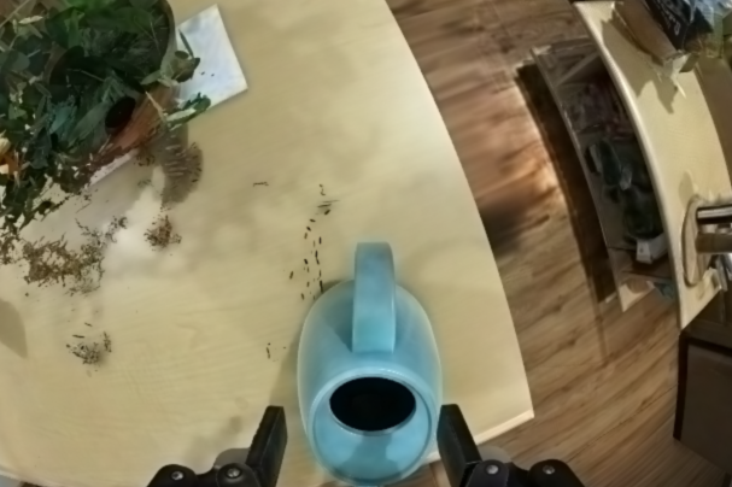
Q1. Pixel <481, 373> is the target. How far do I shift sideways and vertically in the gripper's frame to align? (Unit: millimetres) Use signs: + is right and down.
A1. [139, 114]

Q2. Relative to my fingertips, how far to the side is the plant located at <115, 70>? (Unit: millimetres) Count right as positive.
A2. -224

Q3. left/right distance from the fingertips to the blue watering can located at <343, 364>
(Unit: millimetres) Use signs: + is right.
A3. -11

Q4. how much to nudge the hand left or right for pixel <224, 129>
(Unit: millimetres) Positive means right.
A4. -153

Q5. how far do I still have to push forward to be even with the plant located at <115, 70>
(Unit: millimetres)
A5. 123

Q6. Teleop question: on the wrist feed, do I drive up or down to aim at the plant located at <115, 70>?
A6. up

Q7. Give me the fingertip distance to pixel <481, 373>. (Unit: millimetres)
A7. 267

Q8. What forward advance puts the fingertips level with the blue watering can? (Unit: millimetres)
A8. 53

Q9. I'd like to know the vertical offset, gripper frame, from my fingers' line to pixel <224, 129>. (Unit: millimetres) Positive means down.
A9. -160

